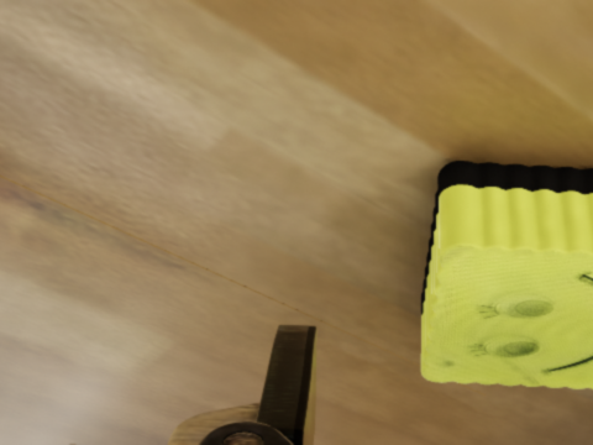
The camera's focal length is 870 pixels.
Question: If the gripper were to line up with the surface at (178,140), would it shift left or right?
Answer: left

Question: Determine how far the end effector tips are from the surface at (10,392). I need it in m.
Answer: 0.158 m

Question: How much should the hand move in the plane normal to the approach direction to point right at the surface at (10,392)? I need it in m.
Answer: left by 0.133 m; down by 0.046 m

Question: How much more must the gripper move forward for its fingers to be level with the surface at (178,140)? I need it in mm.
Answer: 13 mm

